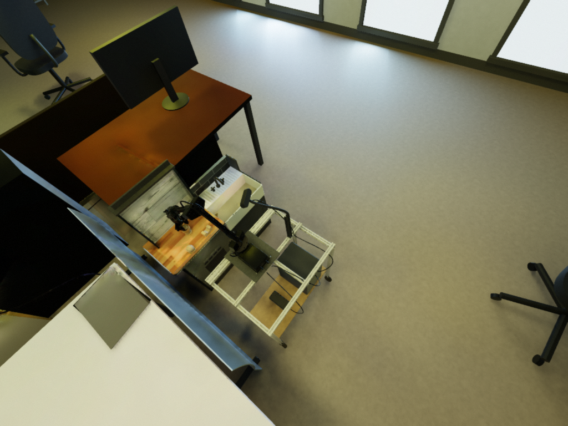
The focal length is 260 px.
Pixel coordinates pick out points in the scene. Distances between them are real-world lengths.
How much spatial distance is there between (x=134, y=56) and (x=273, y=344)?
196.3cm

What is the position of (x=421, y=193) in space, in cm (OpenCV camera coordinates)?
(114.3, -15.9, 212.8)

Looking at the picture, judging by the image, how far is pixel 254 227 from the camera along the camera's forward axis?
1422mm

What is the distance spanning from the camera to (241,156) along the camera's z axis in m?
2.523

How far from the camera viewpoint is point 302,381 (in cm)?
153.3

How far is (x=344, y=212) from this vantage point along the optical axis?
2103 mm

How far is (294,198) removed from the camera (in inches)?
87.11

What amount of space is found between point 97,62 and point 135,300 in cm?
130.2

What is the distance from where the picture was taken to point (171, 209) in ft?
4.030

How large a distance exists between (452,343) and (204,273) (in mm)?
1596

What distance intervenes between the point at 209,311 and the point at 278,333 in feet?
1.808

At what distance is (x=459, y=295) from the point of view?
1702 mm

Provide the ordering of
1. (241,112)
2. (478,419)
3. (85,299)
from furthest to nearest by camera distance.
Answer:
1. (241,112)
2. (478,419)
3. (85,299)

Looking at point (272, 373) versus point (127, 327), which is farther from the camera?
point (272, 373)

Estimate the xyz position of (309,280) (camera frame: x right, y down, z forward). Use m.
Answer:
(0.122, 0.325, 1.238)

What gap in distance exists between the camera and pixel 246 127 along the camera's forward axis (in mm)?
2737

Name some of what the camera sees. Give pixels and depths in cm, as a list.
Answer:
- flat grey rectangle (112,319): 110.9 cm

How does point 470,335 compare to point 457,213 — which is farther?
point 457,213
